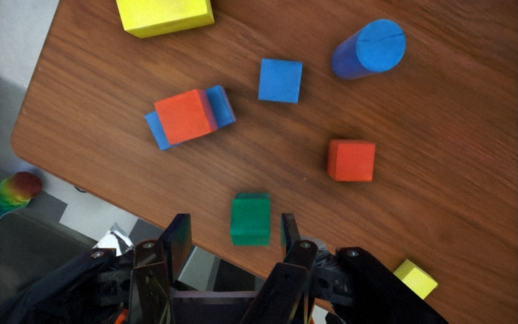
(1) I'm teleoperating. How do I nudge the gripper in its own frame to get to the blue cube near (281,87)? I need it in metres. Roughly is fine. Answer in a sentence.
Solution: The fingertips will meet the blue cube near (281,87) after a gripper-frame move of 0.03 m right, 0.08 m up and 0.05 m forward.
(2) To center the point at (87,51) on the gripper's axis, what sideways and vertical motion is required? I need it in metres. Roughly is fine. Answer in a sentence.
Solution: To line the gripper up with the point at (87,51) in its own frame, it should move 0.12 m left and 0.11 m up.
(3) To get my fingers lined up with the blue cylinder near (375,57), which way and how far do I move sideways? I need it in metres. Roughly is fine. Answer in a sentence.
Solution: The arm's lateral step to align the jaws with the blue cylinder near (375,57) is 0.08 m right.
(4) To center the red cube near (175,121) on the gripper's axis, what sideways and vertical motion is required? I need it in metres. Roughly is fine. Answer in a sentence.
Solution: Aligning the claw with the red cube near (175,121) in the gripper's frame takes 0.04 m left and 0.06 m up.
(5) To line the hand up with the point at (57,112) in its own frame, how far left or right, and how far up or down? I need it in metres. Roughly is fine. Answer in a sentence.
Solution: To line the gripper up with the point at (57,112) in its own frame, it should move 0.16 m left and 0.07 m up.
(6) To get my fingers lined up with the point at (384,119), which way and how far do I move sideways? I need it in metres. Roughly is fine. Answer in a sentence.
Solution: The arm's lateral step to align the jaws with the point at (384,119) is 0.12 m right.
